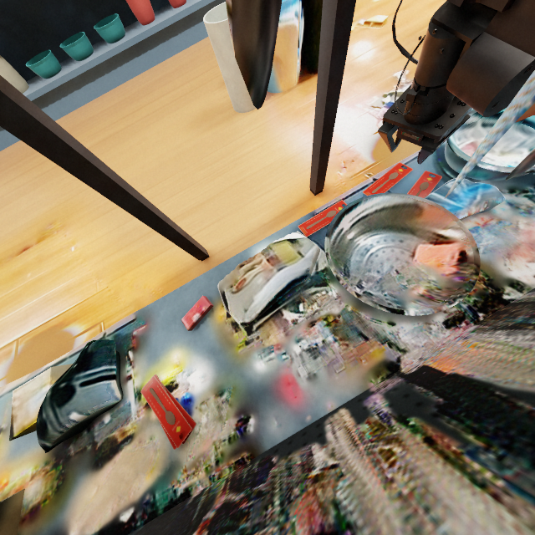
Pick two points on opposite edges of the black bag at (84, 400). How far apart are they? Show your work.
Real size ~ 12.5 cm
Endpoints: (58, 378), (101, 414)
Size in the image = sqrt((101 - 58)**2 + (414 - 378)**2) = 56 px
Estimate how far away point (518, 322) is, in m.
0.268
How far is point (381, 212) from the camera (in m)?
0.413
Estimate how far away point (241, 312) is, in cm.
39.5
